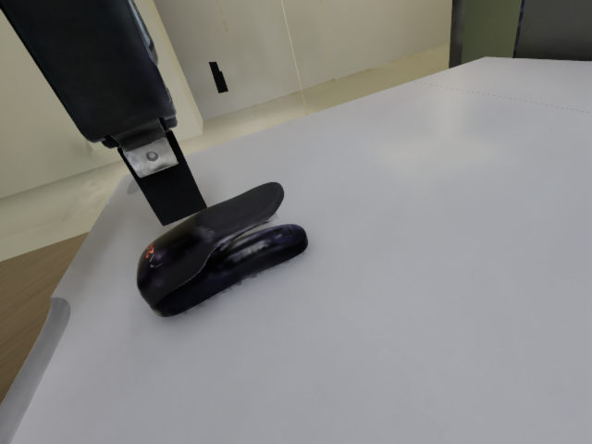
### is the camera less than 200 millimetres away from the surface at (484, 328)
Yes.

### Estimate the distance from the camera to the surface at (127, 267).
291 millimetres.

### From where this photo was taken, how far away is the black stapler at (203, 268)?
221 millimetres.

### Tell me if the surface at (7, 403) is farther away than the surface at (364, 408).
Yes.

### Estimate how far from the lens the surface at (444, 281) is.
190 millimetres.

### Tell me the distance from the viewpoint to the surface at (375, 287).
200 millimetres.

### Looking at this photo, what's the depth of the surface at (309, 305)?
200 millimetres.

### Please estimate how far the black stapler at (203, 268) lies from the surface at (309, 305).
84 millimetres.

